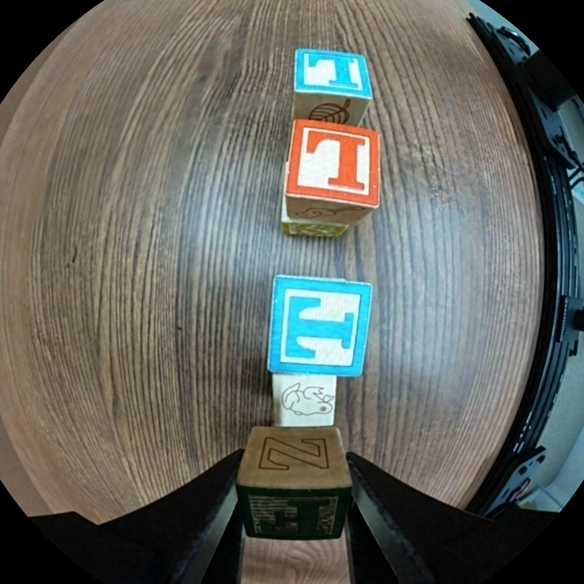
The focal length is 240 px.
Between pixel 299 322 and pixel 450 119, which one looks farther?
pixel 450 119

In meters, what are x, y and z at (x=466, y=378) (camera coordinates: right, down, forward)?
(0.129, 0.064, 0.135)

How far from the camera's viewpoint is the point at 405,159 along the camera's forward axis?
127 millimetres

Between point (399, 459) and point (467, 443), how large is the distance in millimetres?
71

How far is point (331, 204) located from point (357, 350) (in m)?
0.05

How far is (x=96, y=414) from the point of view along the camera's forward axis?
5.48 inches

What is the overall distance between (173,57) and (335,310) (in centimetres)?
25.0

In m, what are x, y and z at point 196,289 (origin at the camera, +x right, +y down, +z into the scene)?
(-0.056, -0.001, 0.132)

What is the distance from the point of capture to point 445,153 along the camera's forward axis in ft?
0.41

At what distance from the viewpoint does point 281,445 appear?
62 millimetres

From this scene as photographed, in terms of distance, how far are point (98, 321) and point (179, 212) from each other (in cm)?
10.2

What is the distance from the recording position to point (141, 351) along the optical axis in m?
0.14

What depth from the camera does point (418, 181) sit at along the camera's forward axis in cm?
12.7

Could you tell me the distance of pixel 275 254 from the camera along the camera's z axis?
13.1 cm

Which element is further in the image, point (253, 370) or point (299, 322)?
point (253, 370)

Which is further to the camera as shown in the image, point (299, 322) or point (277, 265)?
point (277, 265)

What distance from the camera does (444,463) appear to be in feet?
0.46

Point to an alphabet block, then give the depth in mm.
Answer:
[312,336], 69 mm
